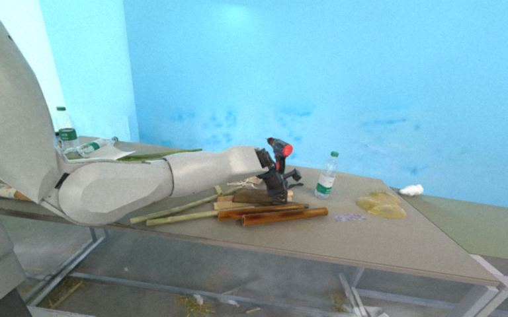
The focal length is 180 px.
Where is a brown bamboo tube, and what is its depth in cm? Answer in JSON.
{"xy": [228, 217], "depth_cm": 61.4}
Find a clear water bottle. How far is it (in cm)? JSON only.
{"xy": [69, 133], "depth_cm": 90.0}
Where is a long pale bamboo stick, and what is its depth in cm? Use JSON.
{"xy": [198, 203], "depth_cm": 68.0}
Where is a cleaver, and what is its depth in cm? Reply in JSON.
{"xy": [260, 197], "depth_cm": 74.6}
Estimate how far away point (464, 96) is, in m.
1.362
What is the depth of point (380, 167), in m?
1.614
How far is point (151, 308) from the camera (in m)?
1.042
